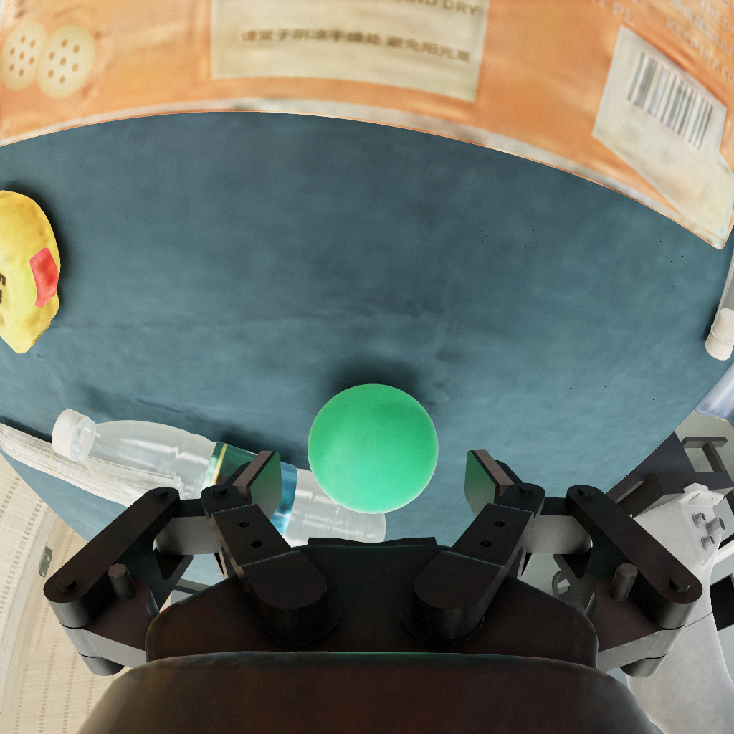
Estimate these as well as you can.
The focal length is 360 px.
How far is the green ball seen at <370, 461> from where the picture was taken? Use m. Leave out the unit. 0.14
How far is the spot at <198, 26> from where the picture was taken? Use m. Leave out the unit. 0.04
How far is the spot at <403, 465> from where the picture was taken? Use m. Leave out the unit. 0.14
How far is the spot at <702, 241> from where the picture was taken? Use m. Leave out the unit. 0.12
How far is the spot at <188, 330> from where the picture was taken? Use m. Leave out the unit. 0.16
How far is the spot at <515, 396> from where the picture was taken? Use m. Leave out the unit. 0.19
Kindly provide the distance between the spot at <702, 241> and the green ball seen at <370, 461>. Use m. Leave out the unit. 0.19
